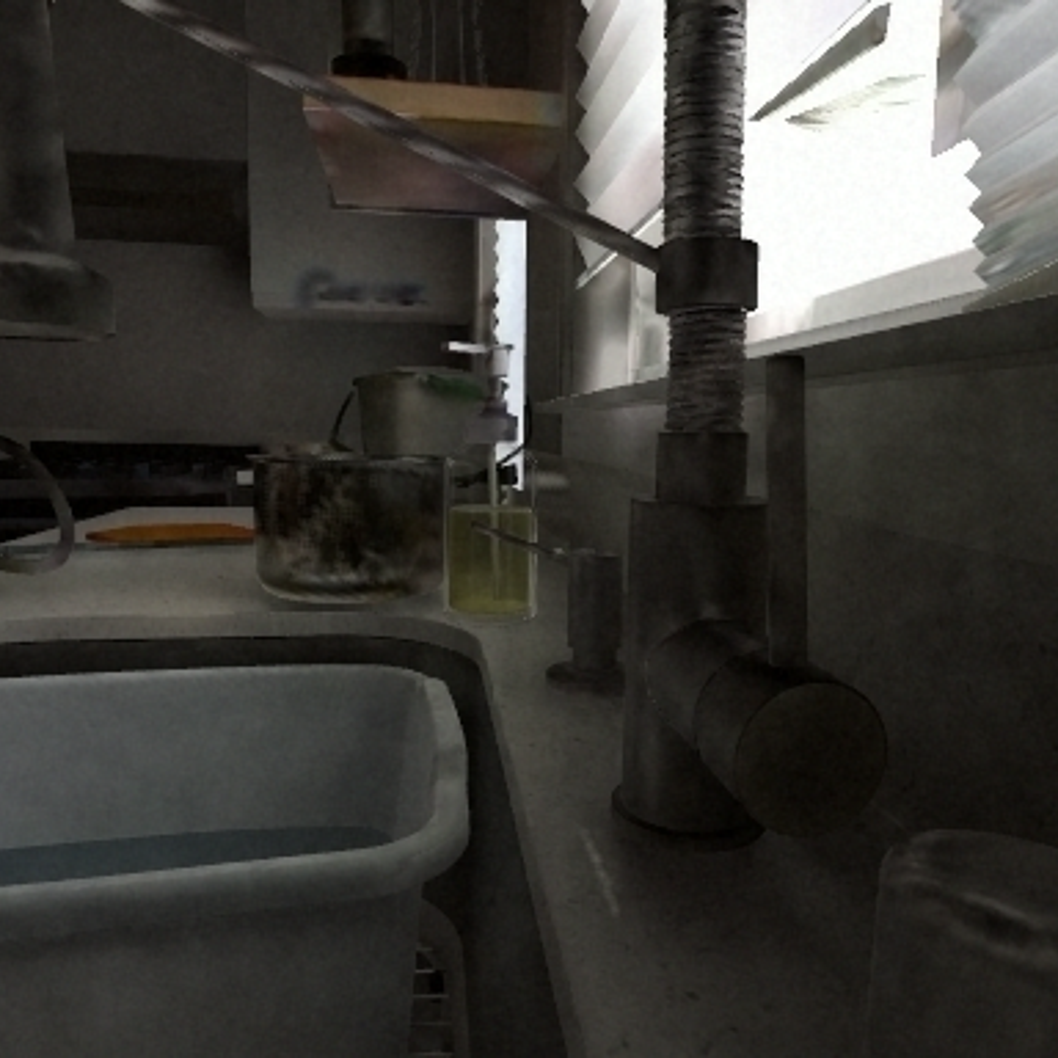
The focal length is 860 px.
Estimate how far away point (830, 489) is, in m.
0.361
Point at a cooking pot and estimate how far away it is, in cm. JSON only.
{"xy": [354, 522], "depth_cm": 64.5}
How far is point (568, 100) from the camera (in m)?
0.986
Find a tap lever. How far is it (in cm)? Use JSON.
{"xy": [783, 745], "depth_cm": 21.7}
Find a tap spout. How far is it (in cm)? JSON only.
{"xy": [6, 279], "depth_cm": 24.2}
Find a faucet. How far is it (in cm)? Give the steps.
Location: (698, 472)
Edge pixels: (688, 851), (696, 306)
Size in the image = √((696 − 688)² + (851 − 306)²) = 545 px
Physical size ≈ 18.0 cm
Depth = focal length × physical size / size in the image = 860 × 18.0 / 545 = 28.4 cm
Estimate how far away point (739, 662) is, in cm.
23.8
